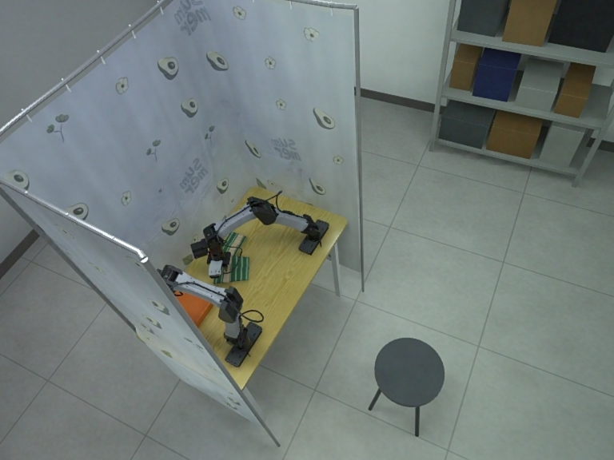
(1) For this image, determine the depth of the spot at pixel (500, 367). Roughly is fine.
Solution: 2.6m.
(2) What's the distance from my viewpoint to the spot at pixel (427, 442)? Roughly is fine.
Solution: 2.5m.
(3) Find the distance between the spot at pixel (71, 265) and the camera. Roughly is fine.
Solution: 1.7m.
(4) Relative to the spot at pixel (479, 353), how far back does the spot at pixel (490, 224) sit? Roughly is fine.
Solution: 0.5m.
(5) Which has more distance from the camera: the spot at pixel (416, 197) or the spot at pixel (363, 339)?
Solution: The spot at pixel (416, 197).
(6) How far off is the spot at pixel (363, 339) from the spot at pixel (427, 442)? Roughly is fine.
Solution: 0.6m.
